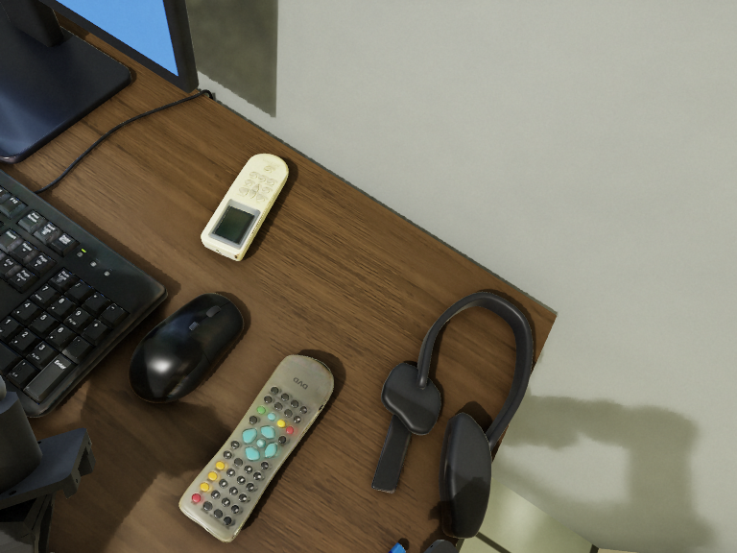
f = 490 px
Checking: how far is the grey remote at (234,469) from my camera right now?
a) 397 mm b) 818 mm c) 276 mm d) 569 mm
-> a)
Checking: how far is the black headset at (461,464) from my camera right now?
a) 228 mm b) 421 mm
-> b)
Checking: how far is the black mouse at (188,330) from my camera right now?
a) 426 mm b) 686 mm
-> a)
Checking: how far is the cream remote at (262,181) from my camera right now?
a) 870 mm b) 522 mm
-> b)
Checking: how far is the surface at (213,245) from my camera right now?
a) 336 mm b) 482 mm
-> b)
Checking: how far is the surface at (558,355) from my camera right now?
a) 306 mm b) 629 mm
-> b)
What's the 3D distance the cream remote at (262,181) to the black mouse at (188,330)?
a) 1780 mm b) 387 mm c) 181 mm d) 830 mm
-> c)
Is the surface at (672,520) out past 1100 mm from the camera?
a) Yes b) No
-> b)
